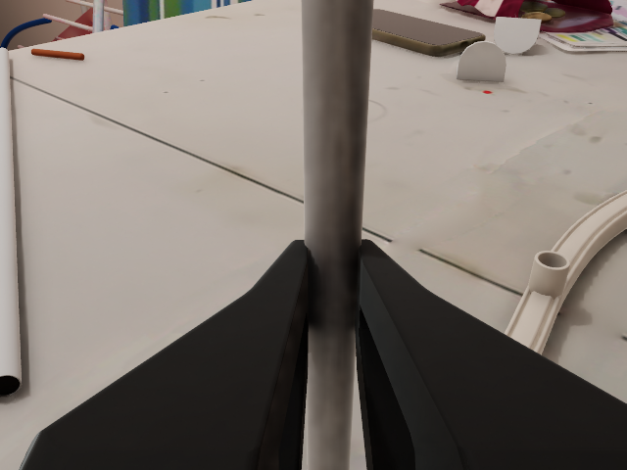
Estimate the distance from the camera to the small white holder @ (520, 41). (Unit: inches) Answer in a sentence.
It's 23.8 inches away.
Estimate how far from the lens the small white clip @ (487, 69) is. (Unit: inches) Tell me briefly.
Roughly 20.9 inches from the viewpoint.
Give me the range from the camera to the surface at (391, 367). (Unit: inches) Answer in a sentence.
I'd estimate 3.1 inches.
